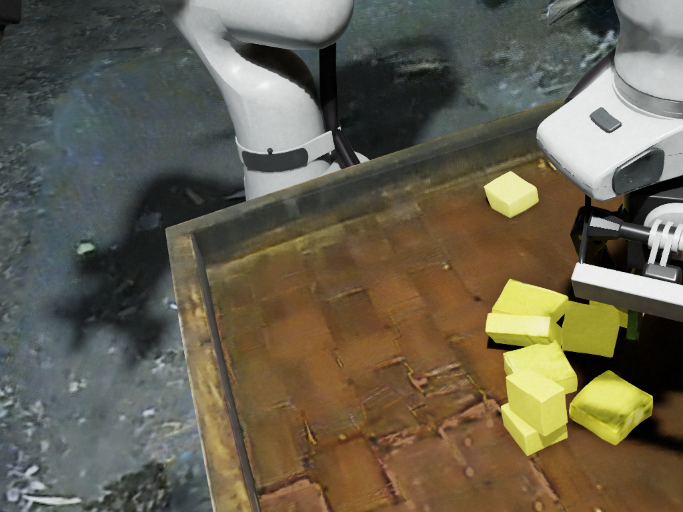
The image puts the spot at pixel (417, 485) at a depth of 68.5 cm.
The distance from the camera to the yellow block seen at (577, 336) is 74.9 cm.
In the real scene, the spot at pixel (599, 321) and the yellow block seen at (577, 336) are separated by 2.3 cm, point to point.
The depth of the spot at pixel (325, 145) is 118.3 cm.
The distance between the lens and the spot at pixel (657, 409) is 69.8 cm.
